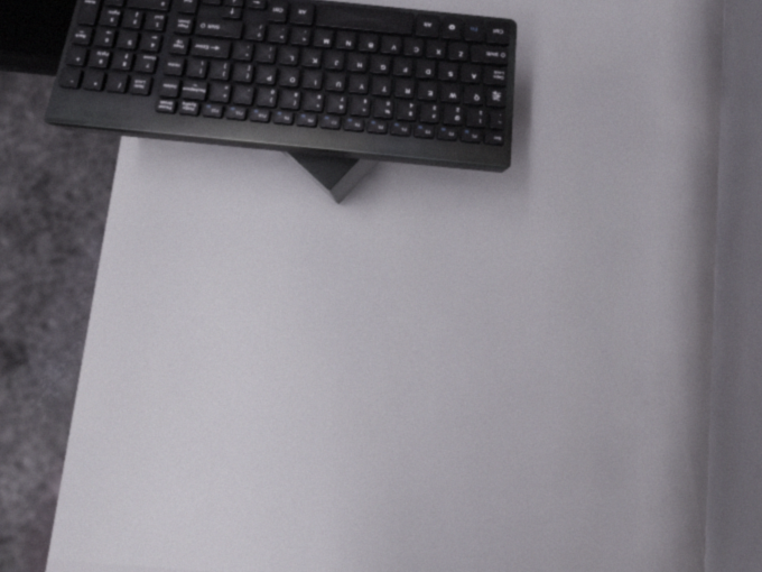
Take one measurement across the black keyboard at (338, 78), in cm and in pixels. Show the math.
Actual size ≈ 36.2 cm
Edges: (62, 52), (513, 96)
Size in the image = sqrt((513 - 62)^2 + (96 - 52)^2) = 453 px
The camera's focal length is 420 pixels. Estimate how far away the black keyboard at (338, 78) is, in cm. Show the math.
Distance = focal length * actual size / size in the image = 420 * 36.2 / 453 = 33.6 cm
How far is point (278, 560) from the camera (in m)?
0.395
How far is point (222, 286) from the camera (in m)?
0.415
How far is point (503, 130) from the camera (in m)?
0.339
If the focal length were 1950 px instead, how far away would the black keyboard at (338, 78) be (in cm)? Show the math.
Distance = focal length * actual size / size in the image = 1950 * 36.2 / 453 = 155.8 cm
